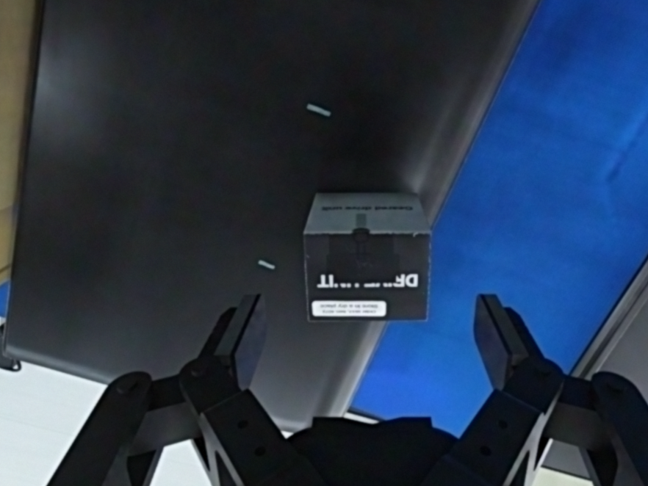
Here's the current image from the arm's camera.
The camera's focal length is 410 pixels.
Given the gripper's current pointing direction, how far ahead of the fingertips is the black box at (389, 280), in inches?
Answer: Approximately 0.7 in.
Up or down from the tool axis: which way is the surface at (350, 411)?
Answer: In the gripper frame, pointing straight at the surface at (350, 411) requires the gripper to move down.
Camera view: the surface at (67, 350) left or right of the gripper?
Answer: From what I can see, left.
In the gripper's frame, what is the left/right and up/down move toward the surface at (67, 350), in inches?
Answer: Go 7.7 in to the left and 3.3 in down.
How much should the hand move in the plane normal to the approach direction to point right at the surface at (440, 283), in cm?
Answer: The in-plane displacement from the gripper axis to the surface at (440, 283) amounts to 6.1 cm to the right and 8.3 cm down.
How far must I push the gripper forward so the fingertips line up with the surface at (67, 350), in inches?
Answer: Approximately 2.8 in.
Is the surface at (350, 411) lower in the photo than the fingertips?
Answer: Yes.
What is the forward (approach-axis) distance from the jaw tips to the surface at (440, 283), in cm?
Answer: Around 15.2 cm forward.
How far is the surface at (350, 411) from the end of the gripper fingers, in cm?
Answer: The surface at (350, 411) is 27.1 cm away.
